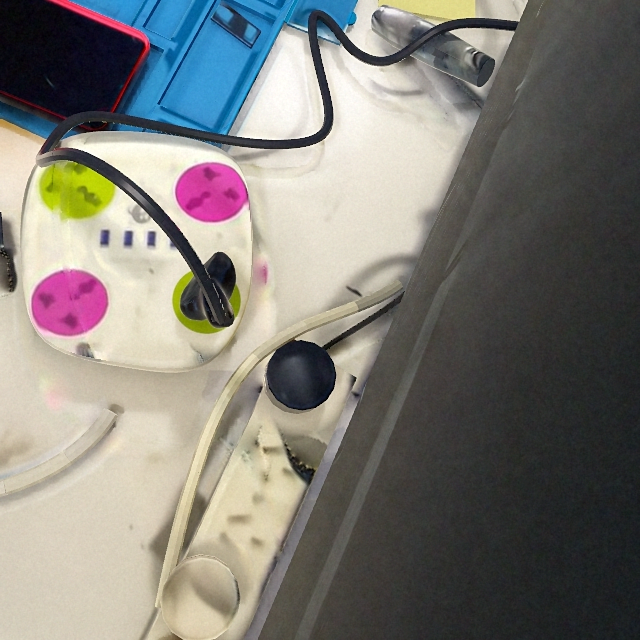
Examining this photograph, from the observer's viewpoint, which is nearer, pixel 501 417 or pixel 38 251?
pixel 501 417

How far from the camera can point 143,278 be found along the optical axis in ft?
1.32

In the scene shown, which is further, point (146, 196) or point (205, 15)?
point (205, 15)

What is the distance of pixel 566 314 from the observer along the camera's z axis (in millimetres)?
164

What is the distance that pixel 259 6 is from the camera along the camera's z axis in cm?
48.9

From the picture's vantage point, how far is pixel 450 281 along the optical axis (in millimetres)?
296

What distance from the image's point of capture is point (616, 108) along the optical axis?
0.20 m

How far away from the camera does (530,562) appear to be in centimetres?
12.8

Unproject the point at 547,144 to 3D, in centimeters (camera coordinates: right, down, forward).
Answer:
(8.1, -6.3, 24.9)

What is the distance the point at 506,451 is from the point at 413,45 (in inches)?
14.68

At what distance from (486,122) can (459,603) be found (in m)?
0.31

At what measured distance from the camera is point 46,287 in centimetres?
39.2

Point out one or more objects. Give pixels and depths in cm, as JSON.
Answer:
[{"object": "small dark rectangular plate", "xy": [245, 27], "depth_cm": 48.5}, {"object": "black power cable", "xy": [121, 180], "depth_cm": 31.1}]

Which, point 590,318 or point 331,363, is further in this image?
point 331,363

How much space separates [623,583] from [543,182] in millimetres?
159

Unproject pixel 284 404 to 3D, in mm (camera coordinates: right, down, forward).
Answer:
(-20, 47, 386)

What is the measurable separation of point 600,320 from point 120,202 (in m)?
0.32

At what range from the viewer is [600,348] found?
0.459 feet
